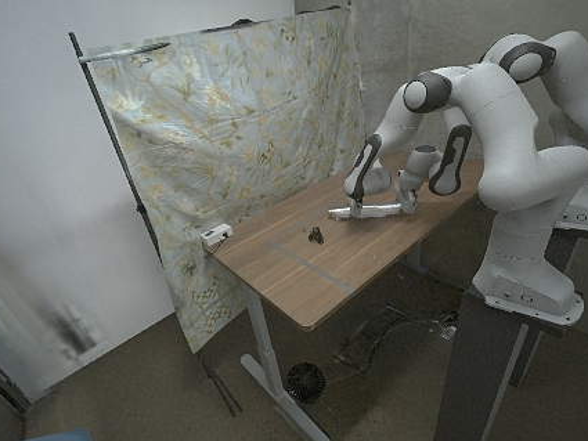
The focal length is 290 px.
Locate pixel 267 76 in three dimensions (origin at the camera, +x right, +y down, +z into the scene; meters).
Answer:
(-0.136, -0.643, 1.320)

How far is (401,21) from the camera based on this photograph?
1.782m

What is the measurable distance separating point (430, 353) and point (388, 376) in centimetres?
29.5

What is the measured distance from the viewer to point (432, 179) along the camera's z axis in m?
1.161

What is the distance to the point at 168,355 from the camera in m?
1.838

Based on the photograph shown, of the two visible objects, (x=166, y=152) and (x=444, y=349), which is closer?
(x=166, y=152)

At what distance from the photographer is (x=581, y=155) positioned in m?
0.744

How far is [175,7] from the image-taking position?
164.7 centimetres

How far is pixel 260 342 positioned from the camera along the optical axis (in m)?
1.346

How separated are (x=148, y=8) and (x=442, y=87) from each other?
5.378 feet

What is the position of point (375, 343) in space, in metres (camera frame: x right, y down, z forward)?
(0.459, 0.740, 1.828)

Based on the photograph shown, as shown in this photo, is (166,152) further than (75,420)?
No

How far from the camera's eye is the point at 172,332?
201.2cm

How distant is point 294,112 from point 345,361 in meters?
1.407

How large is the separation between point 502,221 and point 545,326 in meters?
0.272

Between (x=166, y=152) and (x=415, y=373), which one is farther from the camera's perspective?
(x=415, y=373)

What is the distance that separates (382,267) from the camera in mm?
1086
